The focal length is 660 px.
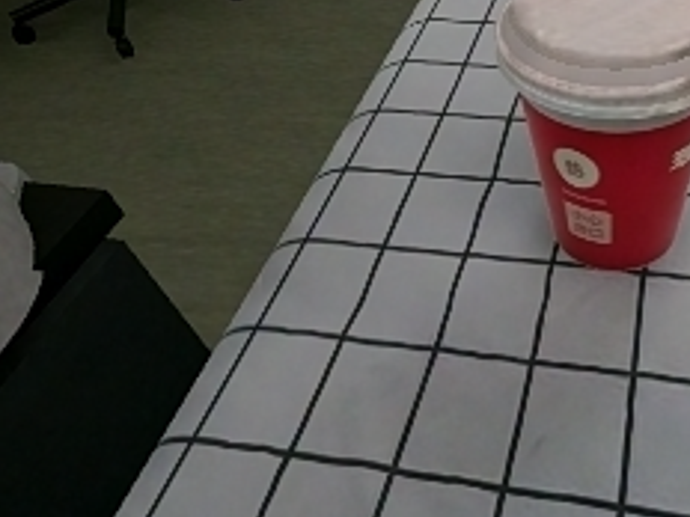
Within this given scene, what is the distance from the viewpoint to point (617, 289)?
0.247m

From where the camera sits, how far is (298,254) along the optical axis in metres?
0.313

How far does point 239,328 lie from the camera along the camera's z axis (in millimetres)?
300

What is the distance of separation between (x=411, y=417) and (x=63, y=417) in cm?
16.8

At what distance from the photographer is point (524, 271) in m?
0.266

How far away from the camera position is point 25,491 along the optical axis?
33.1 centimetres

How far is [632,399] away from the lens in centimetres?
21.7

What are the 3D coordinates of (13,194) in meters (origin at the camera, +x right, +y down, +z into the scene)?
(-0.138, -0.033, 0.362)

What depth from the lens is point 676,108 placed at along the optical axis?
0.173 meters

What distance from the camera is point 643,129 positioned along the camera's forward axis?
0.608ft

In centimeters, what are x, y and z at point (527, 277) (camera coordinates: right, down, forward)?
(7.9, 0.8, 26.4)

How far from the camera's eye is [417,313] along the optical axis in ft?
0.889

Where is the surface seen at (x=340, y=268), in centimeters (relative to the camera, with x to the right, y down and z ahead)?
(0.5, 0.3, 29.9)
